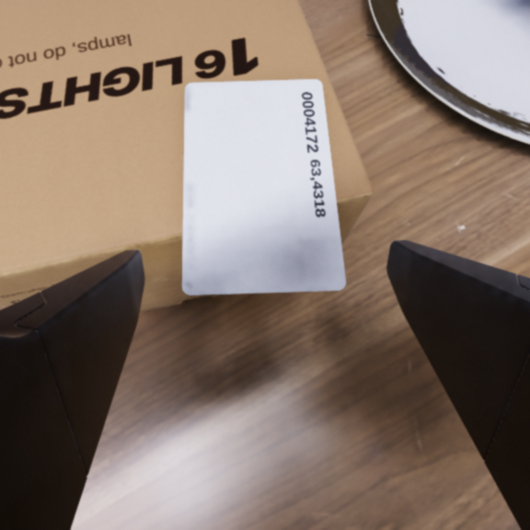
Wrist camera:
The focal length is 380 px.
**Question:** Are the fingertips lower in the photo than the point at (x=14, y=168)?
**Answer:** Yes.

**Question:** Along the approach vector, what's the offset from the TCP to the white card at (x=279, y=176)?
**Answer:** 3.5 centimetres.

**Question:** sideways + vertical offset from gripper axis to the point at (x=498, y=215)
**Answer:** Right 15.0 centimetres, down 2.8 centimetres.

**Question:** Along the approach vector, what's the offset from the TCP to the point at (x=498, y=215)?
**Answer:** 11.3 centimetres.

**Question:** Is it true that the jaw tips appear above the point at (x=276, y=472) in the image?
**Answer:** Yes.

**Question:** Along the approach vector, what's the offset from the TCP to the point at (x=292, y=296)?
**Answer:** 8.1 centimetres.

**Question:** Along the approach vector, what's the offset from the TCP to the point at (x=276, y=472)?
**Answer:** 1.8 centimetres.

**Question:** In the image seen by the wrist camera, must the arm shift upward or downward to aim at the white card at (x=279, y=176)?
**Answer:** Up.

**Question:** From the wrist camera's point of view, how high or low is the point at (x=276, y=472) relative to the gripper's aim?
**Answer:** Down 12.6 centimetres.

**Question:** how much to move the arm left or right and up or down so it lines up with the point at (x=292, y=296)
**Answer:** Right 2.4 centimetres, down 6.4 centimetres.

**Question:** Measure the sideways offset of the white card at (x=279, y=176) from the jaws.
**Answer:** Right 0.7 centimetres.

